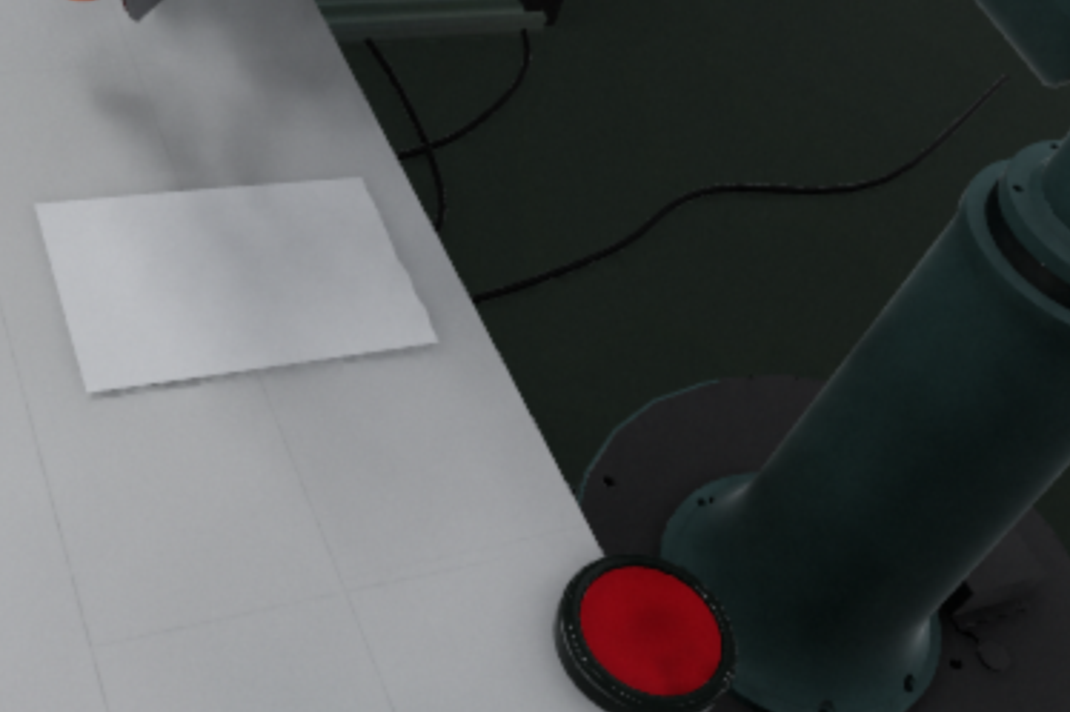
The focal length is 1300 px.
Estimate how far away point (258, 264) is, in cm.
55.8
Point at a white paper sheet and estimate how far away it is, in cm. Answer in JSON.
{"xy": [224, 273], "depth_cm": 55.0}
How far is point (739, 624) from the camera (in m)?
1.028
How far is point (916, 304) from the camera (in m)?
0.820
